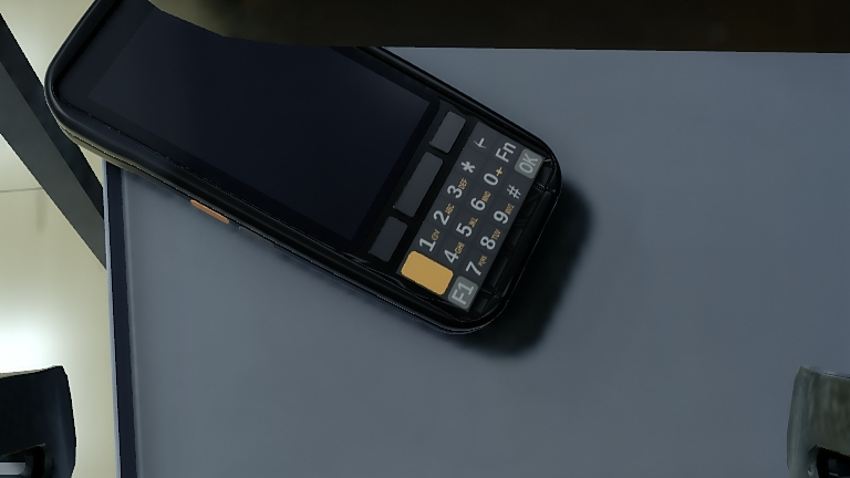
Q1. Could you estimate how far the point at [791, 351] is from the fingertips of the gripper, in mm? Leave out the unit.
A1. 211

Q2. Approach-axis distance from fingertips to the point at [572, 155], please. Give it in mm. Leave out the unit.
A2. 189

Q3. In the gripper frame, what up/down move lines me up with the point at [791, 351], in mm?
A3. down by 62

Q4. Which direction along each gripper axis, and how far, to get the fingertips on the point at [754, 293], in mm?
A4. right by 112, down by 45, forward by 170

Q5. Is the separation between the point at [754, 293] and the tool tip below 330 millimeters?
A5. Yep

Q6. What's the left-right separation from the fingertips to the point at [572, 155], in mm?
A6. right by 51

